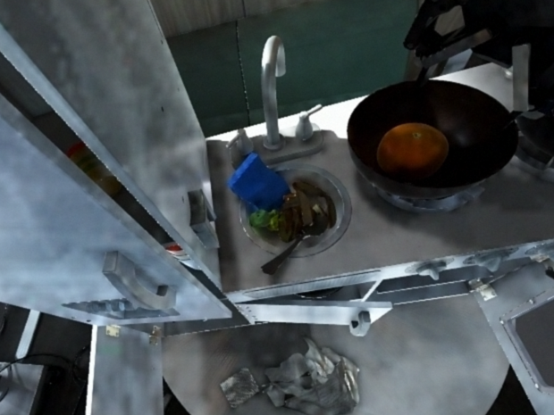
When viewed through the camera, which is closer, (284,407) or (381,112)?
(381,112)

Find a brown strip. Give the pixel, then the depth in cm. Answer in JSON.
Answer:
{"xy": [330, 215], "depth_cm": 48.0}

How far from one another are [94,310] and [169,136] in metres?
0.24

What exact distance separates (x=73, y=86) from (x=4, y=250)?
0.14 meters

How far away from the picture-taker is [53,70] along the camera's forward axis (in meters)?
0.11

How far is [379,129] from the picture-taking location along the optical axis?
0.47 m

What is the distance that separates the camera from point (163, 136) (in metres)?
0.27

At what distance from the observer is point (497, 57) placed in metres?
0.29

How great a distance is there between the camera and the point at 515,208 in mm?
443

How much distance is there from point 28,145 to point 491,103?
1.566 feet

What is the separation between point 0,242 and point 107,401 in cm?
43.6

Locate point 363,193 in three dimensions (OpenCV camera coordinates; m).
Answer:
(0.114, -0.020, 0.466)

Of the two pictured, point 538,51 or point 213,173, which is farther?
point 213,173

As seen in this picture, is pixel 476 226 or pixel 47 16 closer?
pixel 47 16

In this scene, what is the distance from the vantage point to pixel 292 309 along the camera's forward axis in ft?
1.66

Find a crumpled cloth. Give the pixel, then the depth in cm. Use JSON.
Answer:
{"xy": [323, 385], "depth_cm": 67.4}

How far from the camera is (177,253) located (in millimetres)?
406

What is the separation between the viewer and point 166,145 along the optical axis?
27.4cm

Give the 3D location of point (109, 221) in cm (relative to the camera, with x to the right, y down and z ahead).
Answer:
(-10.5, 0.9, 15.9)

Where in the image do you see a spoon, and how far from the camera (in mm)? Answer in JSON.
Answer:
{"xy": [280, 259], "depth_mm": 398}
